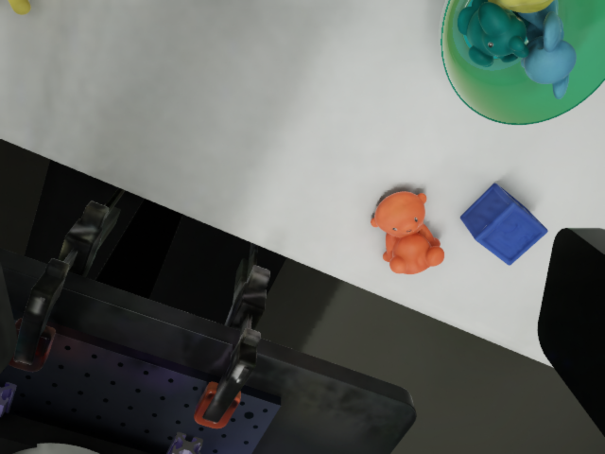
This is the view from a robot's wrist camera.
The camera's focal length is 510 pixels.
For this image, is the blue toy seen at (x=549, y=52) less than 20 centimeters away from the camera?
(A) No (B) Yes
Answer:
A
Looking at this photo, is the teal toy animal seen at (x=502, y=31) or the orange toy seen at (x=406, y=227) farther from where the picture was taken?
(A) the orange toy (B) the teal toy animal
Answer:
A
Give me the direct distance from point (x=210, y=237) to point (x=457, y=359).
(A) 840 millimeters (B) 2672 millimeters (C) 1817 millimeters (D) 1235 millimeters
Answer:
A
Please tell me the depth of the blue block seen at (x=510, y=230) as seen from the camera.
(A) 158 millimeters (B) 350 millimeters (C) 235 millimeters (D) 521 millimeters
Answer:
D
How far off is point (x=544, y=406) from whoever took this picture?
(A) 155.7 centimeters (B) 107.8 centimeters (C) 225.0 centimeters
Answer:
A
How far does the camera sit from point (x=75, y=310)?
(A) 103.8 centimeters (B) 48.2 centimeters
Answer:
B
